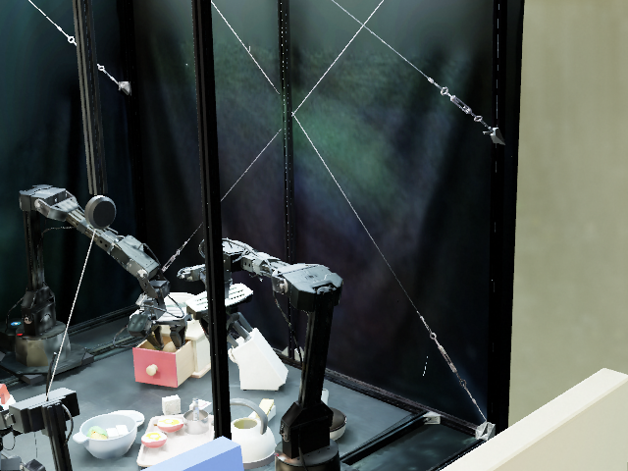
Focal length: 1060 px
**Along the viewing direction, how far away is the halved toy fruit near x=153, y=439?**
2.27 m.

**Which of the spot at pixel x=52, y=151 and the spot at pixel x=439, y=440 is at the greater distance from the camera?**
The spot at pixel x=52, y=151.

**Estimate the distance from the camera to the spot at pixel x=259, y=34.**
2.51 m.

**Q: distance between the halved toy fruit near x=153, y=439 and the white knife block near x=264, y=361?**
0.36 m.

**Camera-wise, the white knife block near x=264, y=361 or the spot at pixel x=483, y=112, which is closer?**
The spot at pixel x=483, y=112.

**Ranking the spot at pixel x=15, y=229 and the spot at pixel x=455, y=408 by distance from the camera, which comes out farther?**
The spot at pixel x=15, y=229.

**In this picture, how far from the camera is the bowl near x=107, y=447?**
2.22 m.

